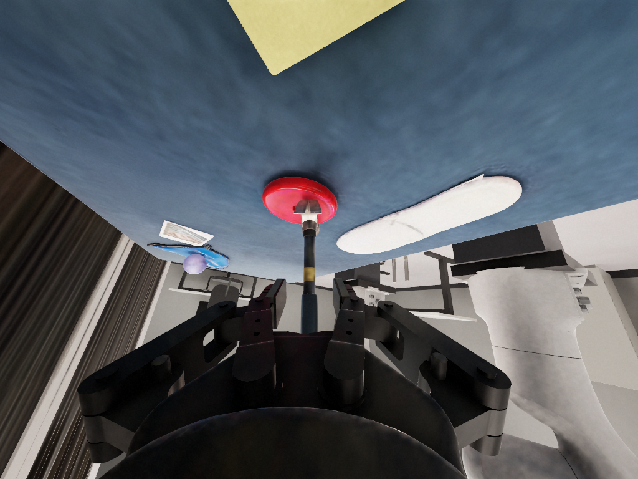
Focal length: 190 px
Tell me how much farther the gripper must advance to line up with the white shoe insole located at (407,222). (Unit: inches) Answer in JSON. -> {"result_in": 4}
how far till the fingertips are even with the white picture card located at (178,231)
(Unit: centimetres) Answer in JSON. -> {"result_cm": 27}
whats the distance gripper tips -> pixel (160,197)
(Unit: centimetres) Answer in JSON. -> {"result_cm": 29}
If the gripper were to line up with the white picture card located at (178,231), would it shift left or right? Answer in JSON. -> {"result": "left"}
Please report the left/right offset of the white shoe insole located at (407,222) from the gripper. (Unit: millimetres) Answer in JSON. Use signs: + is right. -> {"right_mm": 133}
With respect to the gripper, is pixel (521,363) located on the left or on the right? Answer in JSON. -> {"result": "right"}
